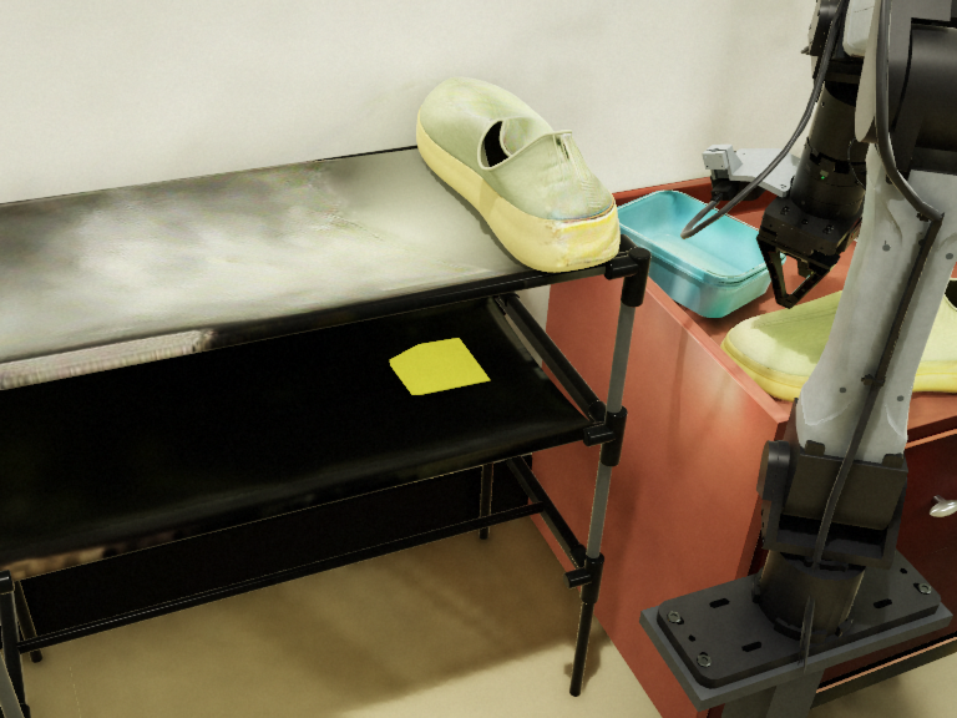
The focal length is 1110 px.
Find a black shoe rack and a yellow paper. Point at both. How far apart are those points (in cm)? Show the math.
Black shoe rack: at (176, 415), depth ≈ 99.1 cm
Yellow paper: at (420, 374), depth ≈ 105.2 cm
Offset across the image ≈ 21.9 cm
Depth offset = 105.2 - 99.1 = 6.1 cm
Distance = √(offset across the image² + depth offset²) = √(21.9² + 6.1²) = 22.7 cm
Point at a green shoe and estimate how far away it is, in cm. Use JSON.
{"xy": [504, 183], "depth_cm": 86.8}
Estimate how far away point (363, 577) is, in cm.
135.2
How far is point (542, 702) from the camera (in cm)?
122.0
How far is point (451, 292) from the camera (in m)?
0.84
